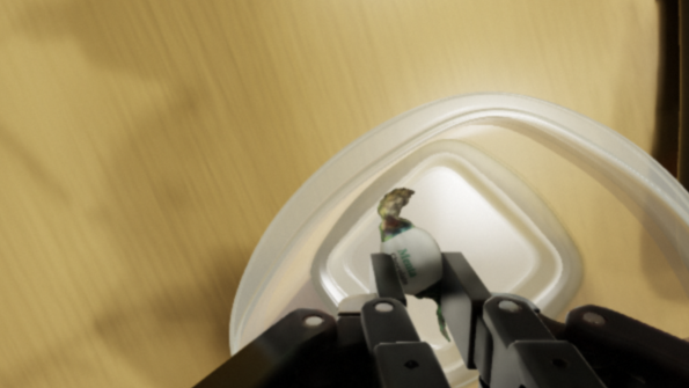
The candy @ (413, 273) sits 163 millimeters from the camera.
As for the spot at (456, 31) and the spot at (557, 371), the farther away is the spot at (456, 31).
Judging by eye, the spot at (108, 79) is 181 millimeters from the camera.
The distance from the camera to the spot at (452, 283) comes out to 153 millimeters.
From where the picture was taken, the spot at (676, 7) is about 171 millimeters away.
